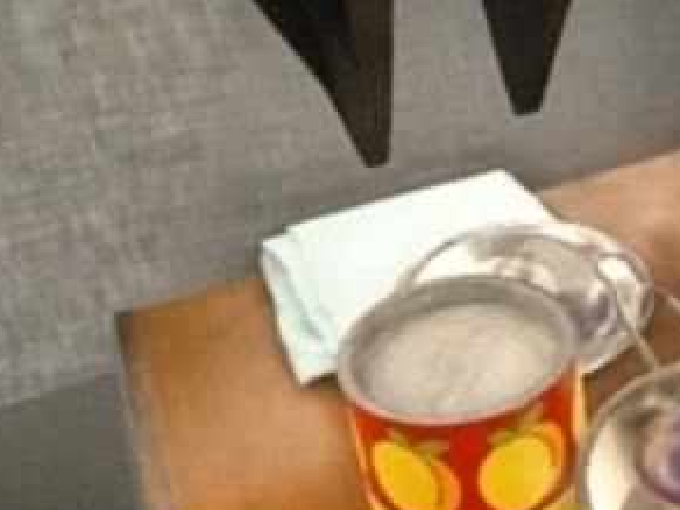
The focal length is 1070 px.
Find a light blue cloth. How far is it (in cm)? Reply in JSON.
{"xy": [324, 303], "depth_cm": 40.0}
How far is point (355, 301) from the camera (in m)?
0.397
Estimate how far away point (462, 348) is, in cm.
29.5
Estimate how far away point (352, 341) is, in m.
0.293
